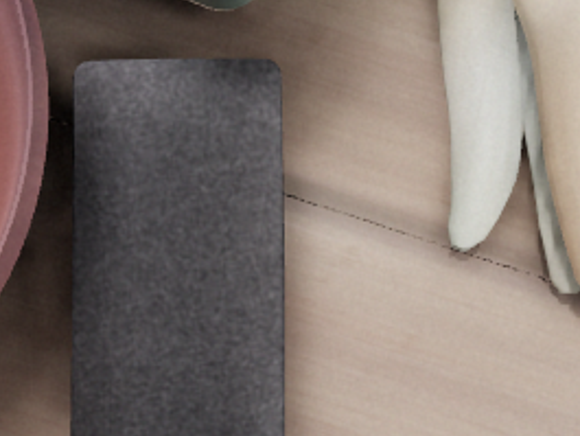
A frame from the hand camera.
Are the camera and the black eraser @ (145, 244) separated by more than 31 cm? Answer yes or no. No.
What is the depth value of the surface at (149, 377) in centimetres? Looks like 16 cm.
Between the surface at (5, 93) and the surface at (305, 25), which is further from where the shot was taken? The surface at (305, 25), by depth.
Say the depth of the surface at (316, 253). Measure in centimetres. The surface at (316, 253) sits about 20 cm away.
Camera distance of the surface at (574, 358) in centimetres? Somewhere near 20 cm.
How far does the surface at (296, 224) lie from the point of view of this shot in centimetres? 20 cm from the camera.
